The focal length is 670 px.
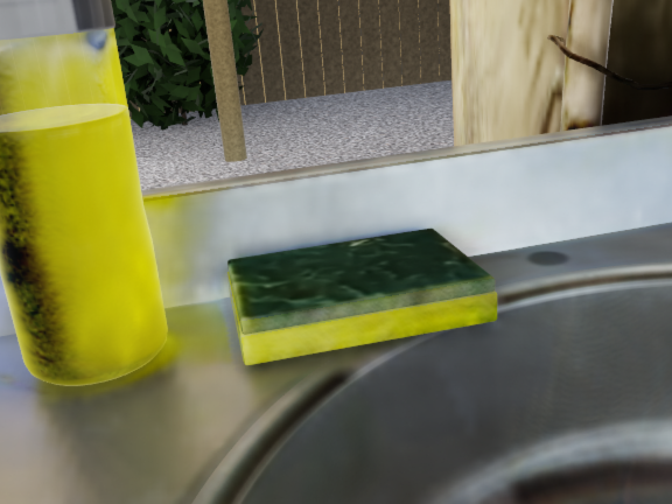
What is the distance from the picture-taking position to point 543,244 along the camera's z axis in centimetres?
35.0

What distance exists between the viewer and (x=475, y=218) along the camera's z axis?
0.34m

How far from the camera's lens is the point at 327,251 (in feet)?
1.02

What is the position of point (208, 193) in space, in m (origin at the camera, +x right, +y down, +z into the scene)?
(-0.059, -0.027, 0.306)

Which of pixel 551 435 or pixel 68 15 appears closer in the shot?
pixel 68 15

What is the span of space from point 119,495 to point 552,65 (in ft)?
1.06

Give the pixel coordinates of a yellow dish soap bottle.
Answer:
[75,118]

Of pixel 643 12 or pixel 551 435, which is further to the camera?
pixel 643 12

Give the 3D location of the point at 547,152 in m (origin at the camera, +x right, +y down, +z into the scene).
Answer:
(0.107, -0.050, 0.341)

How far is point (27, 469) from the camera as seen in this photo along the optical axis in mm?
205

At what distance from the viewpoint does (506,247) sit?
347mm

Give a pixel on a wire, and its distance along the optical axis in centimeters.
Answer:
[599,67], 35.1 centimeters

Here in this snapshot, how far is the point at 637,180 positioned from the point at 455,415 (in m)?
0.16

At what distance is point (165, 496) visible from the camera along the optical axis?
0.19m

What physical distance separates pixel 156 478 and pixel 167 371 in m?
0.06

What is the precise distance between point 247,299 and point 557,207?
0.18 m

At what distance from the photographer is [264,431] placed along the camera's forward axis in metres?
0.22

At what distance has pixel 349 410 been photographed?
249mm

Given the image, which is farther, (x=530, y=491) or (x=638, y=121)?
(x=638, y=121)
